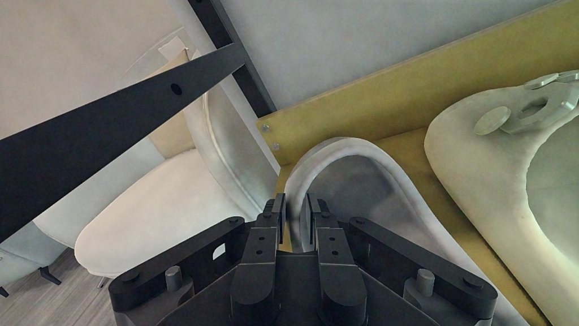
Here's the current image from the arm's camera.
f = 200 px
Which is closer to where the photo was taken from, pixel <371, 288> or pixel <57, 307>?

Pixel <371, 288>.

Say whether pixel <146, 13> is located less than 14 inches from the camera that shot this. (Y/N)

N.

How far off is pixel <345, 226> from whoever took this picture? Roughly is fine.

Approximately 4 inches.

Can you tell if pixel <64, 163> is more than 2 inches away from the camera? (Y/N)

Y.

